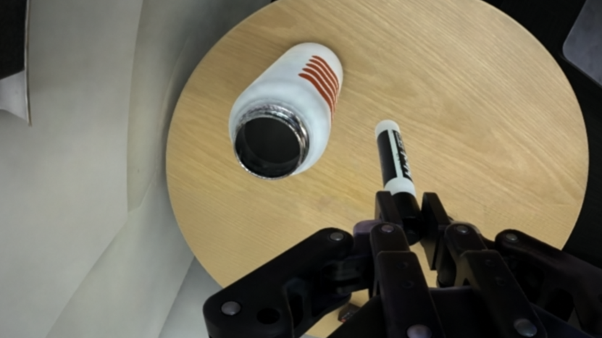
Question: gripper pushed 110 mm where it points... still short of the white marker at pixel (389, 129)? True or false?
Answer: false

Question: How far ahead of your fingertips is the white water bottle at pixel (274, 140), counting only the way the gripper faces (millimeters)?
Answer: 205

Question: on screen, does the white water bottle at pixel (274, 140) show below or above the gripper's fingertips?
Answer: above

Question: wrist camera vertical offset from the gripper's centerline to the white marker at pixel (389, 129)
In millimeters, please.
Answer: up: 22

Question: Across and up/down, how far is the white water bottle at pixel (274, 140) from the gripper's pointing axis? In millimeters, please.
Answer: left: 108, down: 14

